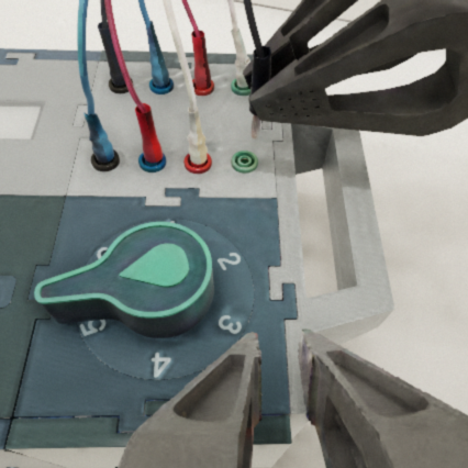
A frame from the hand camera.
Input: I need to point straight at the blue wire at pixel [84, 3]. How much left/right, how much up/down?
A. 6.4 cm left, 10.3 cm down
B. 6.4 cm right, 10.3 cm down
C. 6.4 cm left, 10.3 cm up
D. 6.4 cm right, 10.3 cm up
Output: C
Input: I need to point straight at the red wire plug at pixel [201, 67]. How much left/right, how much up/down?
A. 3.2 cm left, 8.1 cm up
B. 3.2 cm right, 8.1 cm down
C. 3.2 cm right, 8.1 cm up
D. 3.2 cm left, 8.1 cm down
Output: A
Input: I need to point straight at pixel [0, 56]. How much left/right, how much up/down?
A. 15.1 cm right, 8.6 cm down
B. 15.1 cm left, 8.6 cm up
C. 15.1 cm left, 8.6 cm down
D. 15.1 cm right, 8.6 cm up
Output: B
